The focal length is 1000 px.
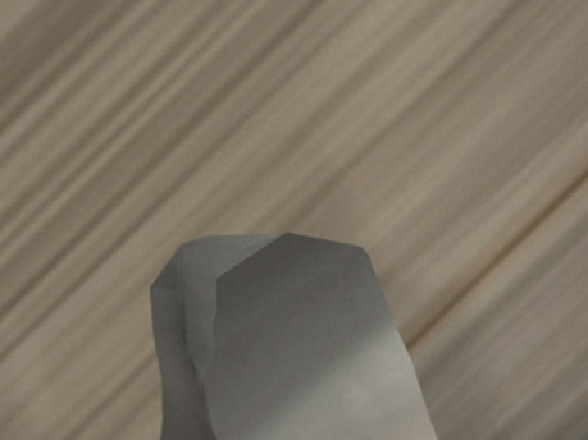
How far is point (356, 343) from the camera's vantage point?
0.097 meters

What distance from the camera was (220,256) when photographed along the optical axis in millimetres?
89

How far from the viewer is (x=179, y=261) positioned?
9.2 centimetres

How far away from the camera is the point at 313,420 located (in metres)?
0.092

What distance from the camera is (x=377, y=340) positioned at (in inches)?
3.90

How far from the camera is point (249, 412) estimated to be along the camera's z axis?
0.287 feet

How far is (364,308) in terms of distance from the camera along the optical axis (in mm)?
98

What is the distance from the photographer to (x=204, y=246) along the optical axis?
0.092 metres

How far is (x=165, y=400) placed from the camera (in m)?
0.100

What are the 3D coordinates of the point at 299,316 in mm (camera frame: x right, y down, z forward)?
(0, 9, 93)
